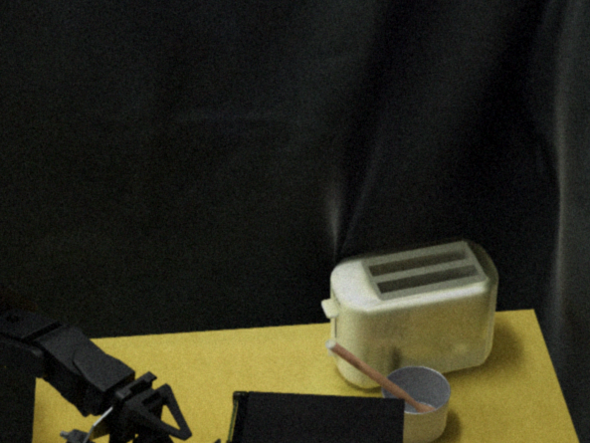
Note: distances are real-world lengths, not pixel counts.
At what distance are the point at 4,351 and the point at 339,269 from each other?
0.516m

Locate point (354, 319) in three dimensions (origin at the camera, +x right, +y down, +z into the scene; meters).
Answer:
(0.088, 0.143, 2.157)

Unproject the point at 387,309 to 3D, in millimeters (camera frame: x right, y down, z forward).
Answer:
(135, 128, 2143)

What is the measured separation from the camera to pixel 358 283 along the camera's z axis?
2.187 meters

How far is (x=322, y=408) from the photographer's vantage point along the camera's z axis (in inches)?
75.82

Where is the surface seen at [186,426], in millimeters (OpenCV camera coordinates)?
(-137, 259, 1864)

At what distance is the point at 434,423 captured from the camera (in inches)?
83.73

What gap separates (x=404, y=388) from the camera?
7.223 ft

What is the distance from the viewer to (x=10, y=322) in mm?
2029

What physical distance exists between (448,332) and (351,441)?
0.380 meters

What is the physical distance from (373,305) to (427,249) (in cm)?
15.6

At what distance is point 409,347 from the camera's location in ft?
7.219

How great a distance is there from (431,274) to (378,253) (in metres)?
0.091

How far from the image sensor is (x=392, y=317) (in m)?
2.152

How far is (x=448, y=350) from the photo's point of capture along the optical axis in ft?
7.307

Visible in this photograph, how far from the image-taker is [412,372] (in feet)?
7.173
